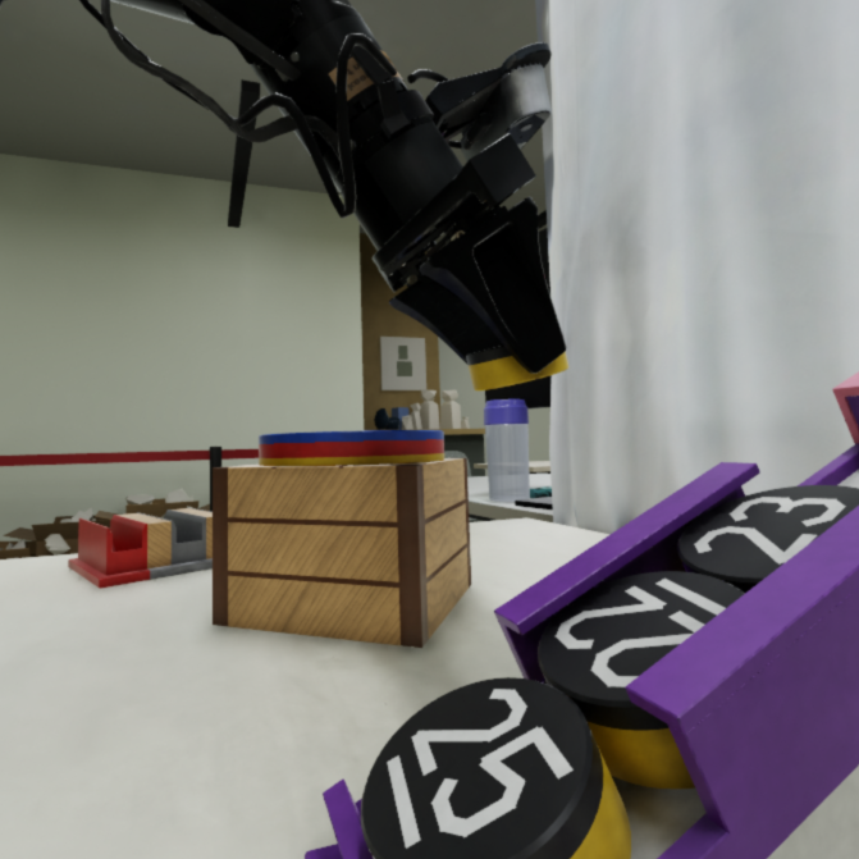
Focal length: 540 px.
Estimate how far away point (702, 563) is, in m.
0.14
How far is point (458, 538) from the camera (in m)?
0.38
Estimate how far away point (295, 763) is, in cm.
18.4
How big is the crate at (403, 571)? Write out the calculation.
Actual span ≈ 17.4 cm
Edges: (212, 553), (469, 553)
Span in the image = 469 − 212 = 257 px
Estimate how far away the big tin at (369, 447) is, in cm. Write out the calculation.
Actual span ≈ 11.9 cm
Edges: (258, 450), (444, 445)
Span in the image = √((444 − 258)² + (450 − 445)²) = 186 px
Distance from the camera = focal length × actual span / span in the image = 540 × 11.9 / 186 = 34.5 cm
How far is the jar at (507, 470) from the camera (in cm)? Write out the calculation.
Actual span ≈ 13.8 cm
Edges: (506, 425), (508, 501)
Span in the image = √((508 − 506)² + (501 − 425)²) = 76 px
Distance from the camera = focal length × actual span / span in the image = 540 × 13.8 / 76 = 98.1 cm
